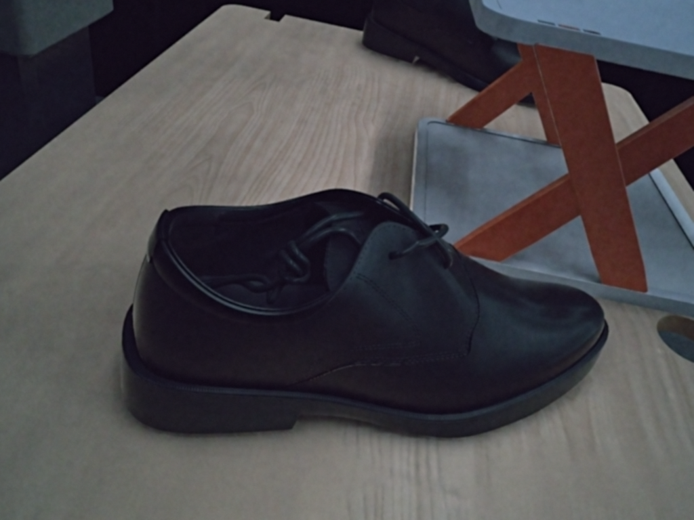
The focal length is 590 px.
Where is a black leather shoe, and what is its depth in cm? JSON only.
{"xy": [494, 358], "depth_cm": 31.1}
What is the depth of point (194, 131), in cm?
54.2
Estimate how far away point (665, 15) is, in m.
0.426
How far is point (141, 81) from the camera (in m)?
0.607
